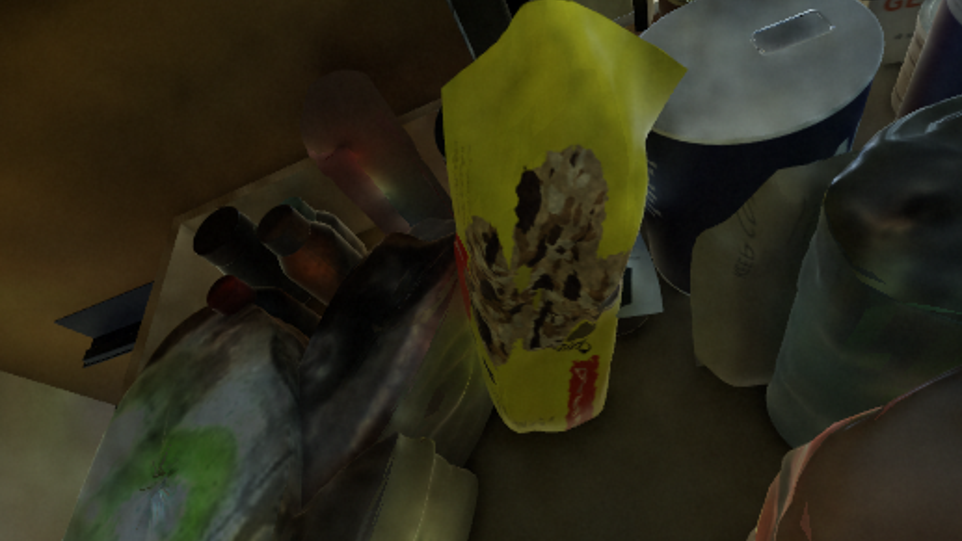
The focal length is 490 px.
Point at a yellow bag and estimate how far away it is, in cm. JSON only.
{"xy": [559, 121], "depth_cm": 14.2}
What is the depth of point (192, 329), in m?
0.289
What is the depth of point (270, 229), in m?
0.300
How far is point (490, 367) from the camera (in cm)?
23.3
